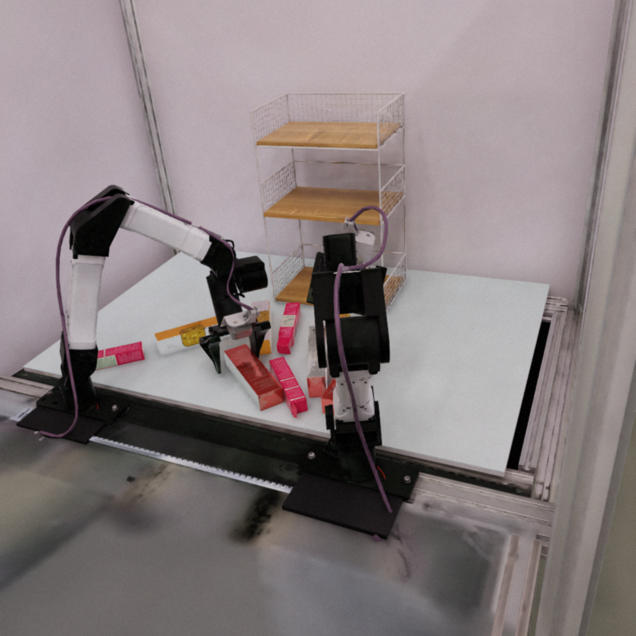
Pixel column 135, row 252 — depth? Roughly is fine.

About 1.9 metres.

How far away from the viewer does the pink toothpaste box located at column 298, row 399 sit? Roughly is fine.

About 1.2 metres.

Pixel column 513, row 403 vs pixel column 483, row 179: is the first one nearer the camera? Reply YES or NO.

YES.

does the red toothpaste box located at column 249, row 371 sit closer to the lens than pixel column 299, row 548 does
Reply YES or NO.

NO.

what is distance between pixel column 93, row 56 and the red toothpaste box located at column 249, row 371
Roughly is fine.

About 0.9 metres.

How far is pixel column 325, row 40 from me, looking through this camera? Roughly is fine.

About 1.5 metres.

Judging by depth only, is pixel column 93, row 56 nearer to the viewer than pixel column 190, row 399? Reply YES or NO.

NO.

